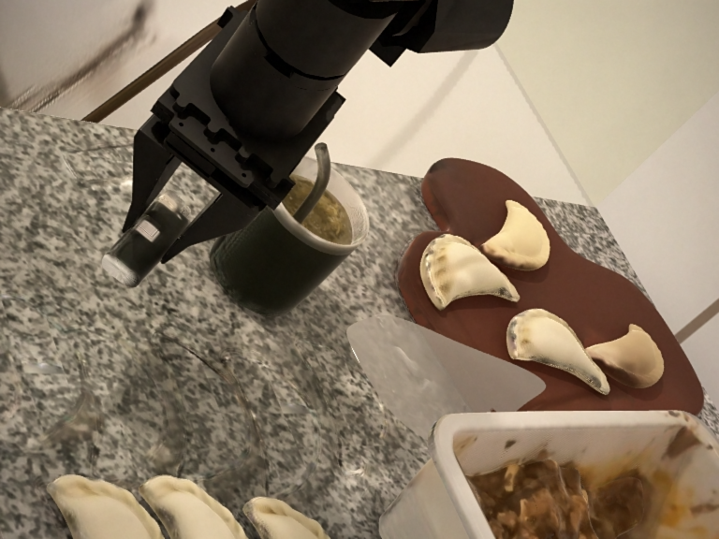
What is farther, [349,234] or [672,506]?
[672,506]

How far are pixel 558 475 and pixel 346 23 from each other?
1.253 feet

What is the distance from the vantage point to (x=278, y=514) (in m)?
0.788

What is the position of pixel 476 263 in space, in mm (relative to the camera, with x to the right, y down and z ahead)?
(87, -5, 1042)

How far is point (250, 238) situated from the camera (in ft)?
2.905

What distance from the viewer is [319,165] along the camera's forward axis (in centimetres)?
82.7

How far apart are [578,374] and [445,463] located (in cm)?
31.1

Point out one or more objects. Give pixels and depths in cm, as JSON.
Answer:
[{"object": "uncooked empanada", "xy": [473, 273], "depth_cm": 103.6}, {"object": "translucent plastic sheet", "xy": [394, 349], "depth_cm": 97.2}, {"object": "metal drinking straw", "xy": [321, 182], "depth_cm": 83.9}]

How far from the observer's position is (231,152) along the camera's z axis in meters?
0.702

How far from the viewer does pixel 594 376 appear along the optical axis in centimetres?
107.0

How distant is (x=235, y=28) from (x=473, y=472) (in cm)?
31.5

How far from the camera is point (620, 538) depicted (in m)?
1.001

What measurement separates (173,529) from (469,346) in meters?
0.339

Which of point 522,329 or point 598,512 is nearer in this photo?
point 598,512

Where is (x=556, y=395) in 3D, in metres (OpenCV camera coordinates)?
(0.148, 0.094, 1.046)

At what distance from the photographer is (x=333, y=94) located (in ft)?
2.457

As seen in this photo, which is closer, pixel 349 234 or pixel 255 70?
pixel 255 70

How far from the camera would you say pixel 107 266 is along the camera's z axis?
29.15 inches
